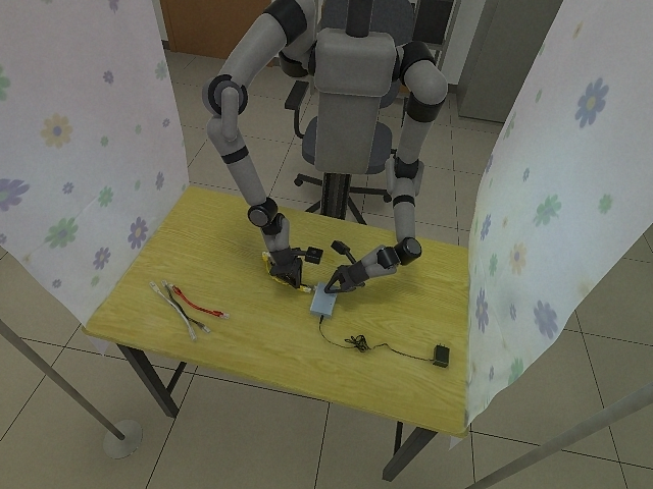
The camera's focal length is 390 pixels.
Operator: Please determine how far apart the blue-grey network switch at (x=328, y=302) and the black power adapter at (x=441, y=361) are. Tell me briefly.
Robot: Looks like 0.33 meters.
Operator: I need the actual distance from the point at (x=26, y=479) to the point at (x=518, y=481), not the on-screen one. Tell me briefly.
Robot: About 1.83 meters apart.
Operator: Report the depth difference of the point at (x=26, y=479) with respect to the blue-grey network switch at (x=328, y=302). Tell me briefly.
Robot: 0.31 meters, approximately.
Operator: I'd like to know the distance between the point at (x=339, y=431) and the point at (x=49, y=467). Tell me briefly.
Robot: Just about 1.08 meters.
